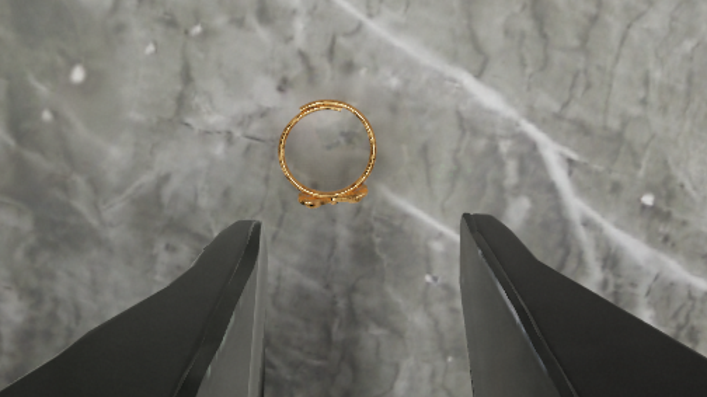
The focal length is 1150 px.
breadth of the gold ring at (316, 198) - 2.1 cm.
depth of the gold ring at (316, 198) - 24.5 cm.
